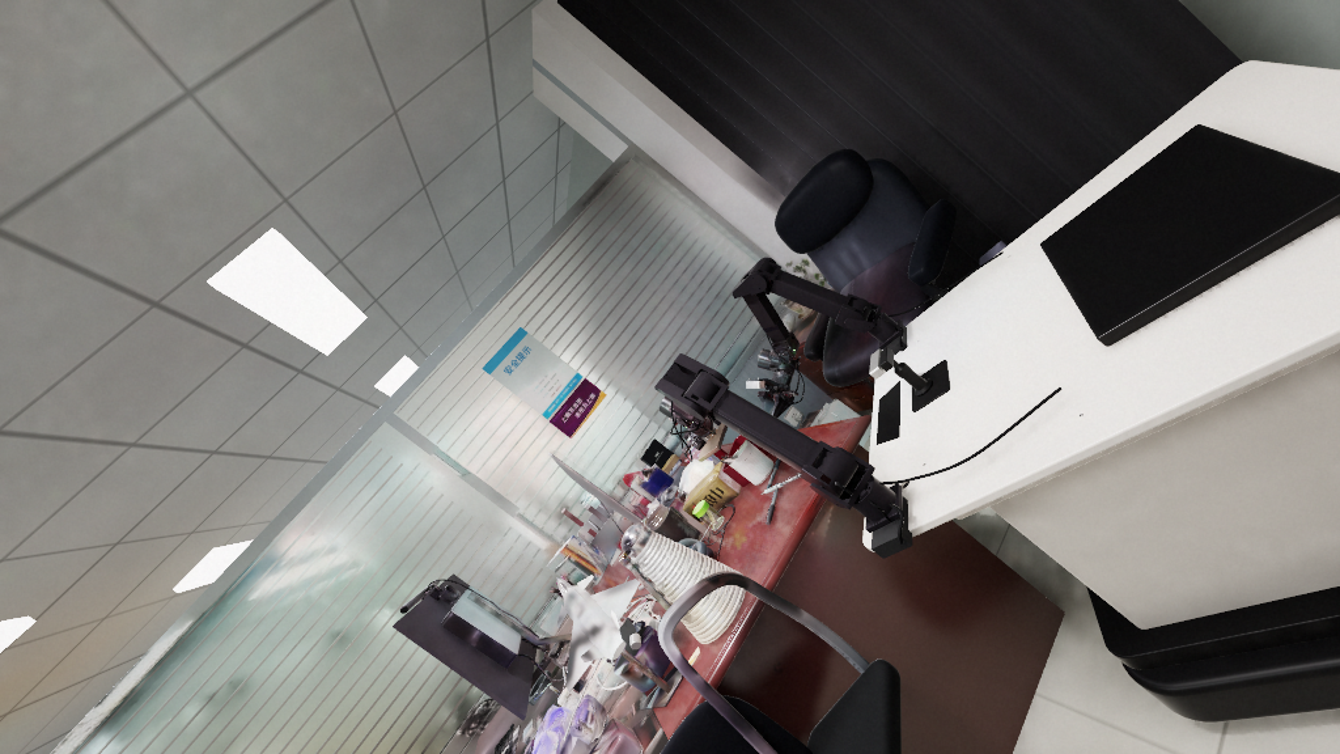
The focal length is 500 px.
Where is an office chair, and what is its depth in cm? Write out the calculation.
Position in the image: (872, 703)
Edges: (672, 662), (889, 662)
Size in pixels = 889 - 672 = 217 px
Actual size: about 40.8 cm
Distance = focal length * actual size / size in pixels = 500 * 40.8 / 217 = 94.0 cm
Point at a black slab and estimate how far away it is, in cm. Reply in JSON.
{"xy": [1174, 210], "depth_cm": 71.5}
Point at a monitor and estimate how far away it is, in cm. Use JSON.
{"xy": [475, 628], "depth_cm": 140.6}
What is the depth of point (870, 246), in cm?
213.5
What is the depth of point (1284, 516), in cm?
70.1
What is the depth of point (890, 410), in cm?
107.2
